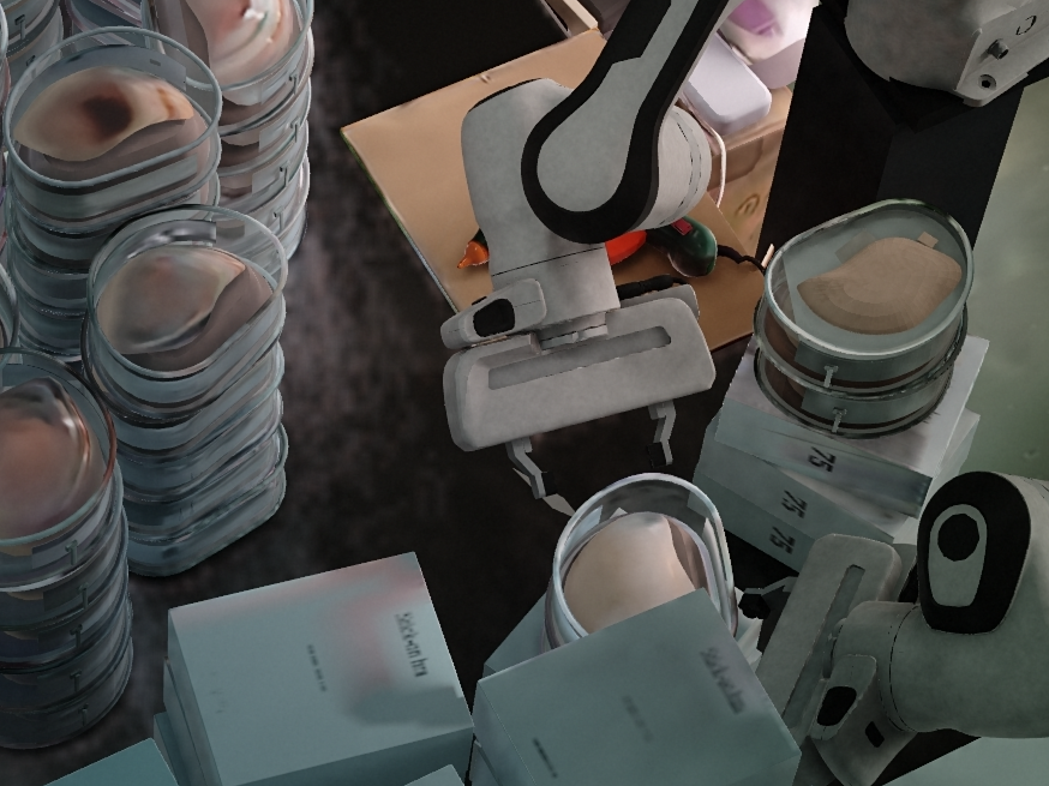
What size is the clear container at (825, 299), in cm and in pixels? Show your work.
Physical size ≈ 15.6 cm
Edges: (838, 396), (887, 199)
Size in the image = √((887 − 838)² + (396 − 199)²) = 203 px
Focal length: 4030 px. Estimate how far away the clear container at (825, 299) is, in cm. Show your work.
Depth = focal length × physical size / size in the image = 4030 × 15.6 / 203 = 309.7 cm
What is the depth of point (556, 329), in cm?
294.9
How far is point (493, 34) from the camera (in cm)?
349.4
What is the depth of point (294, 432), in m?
3.27
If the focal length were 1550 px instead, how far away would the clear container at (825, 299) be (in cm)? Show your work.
Depth = focal length × physical size / size in the image = 1550 × 15.6 / 203 = 119.1 cm
